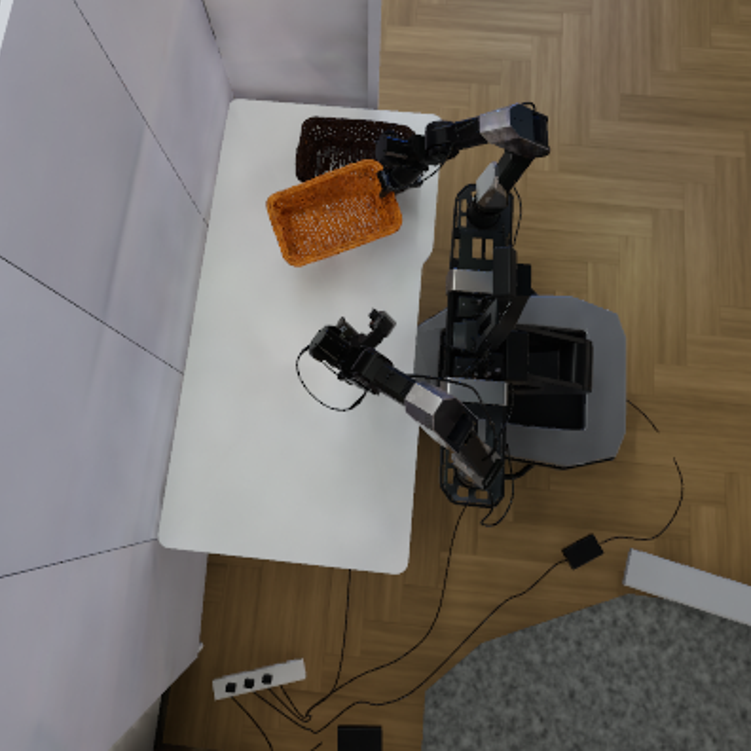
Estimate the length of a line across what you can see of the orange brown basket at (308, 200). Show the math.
True size ≈ 19.5 cm
Edge pixels: (320, 176), (347, 250)
Size in pixels = √((347 − 320)² + (250 − 176)²) = 79 px
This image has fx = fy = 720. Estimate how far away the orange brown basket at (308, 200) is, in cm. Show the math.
Distance = focal length × true size ÷ size in pixels = 720 × 19.5 ÷ 79 = 177.7 cm
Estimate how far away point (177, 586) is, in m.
2.001
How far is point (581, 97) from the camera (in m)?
2.832
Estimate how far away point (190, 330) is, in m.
1.878
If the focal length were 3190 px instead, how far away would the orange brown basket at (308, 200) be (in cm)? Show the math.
Distance = focal length × true size ÷ size in pixels = 3190 × 19.5 ÷ 79 = 787.4 cm
